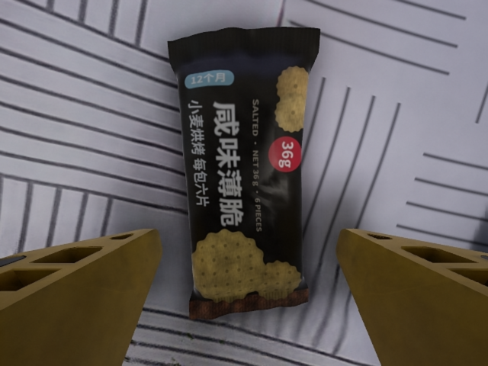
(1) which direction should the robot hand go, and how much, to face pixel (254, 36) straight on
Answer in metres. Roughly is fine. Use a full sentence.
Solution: Pointing the fingers straight at pixel (254, 36) calls for a shift of 0.00m right and 0.08m up.
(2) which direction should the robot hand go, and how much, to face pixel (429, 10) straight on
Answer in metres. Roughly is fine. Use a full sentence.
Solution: Pointing the fingers straight at pixel (429, 10) calls for a shift of 0.09m right and 0.10m up.
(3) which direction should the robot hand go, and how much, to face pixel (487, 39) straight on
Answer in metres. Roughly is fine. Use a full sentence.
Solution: Pointing the fingers straight at pixel (487, 39) calls for a shift of 0.12m right and 0.08m up.
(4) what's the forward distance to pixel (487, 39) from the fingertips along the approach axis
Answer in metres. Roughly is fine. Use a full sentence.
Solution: Measured along the approach axis, the fingertips are short of pixel (487, 39) by 0.05m.
